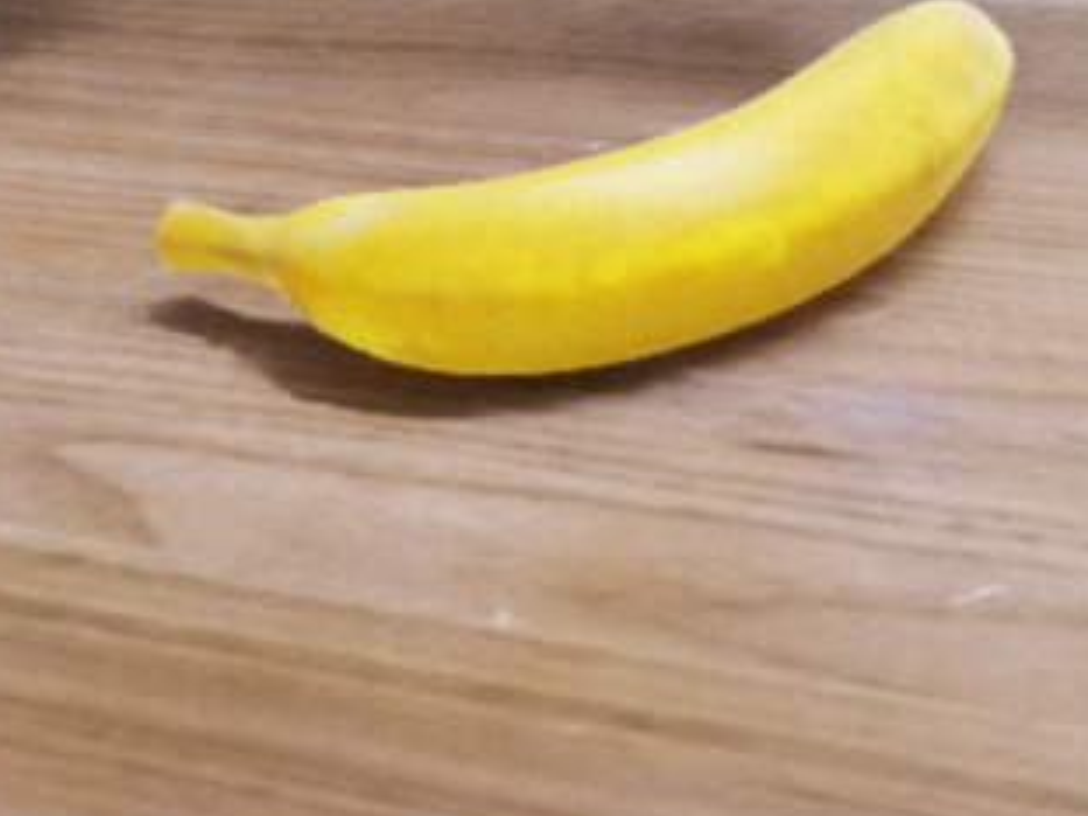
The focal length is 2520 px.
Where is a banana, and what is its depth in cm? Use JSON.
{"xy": [715, 246], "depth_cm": 41.3}
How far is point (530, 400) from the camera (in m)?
0.414
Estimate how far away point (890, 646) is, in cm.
34.2
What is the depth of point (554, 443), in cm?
40.0
